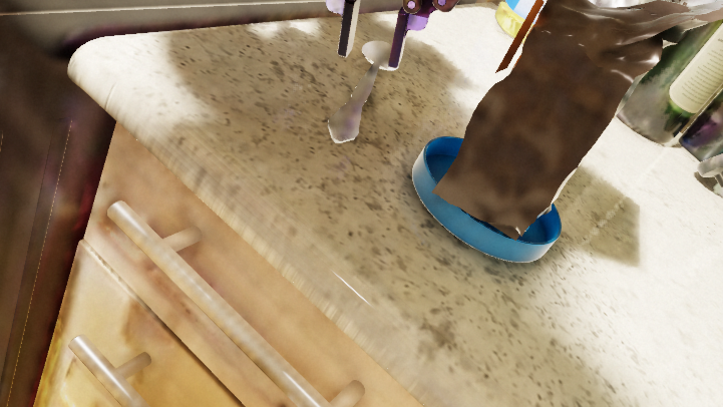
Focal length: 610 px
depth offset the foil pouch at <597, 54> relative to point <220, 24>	-138 mm
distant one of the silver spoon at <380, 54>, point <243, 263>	the silver spoon at <380, 54>
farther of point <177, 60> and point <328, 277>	point <177, 60>
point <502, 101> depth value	295 mm
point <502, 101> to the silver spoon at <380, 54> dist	205 mm
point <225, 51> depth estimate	379 mm
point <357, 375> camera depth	324 mm
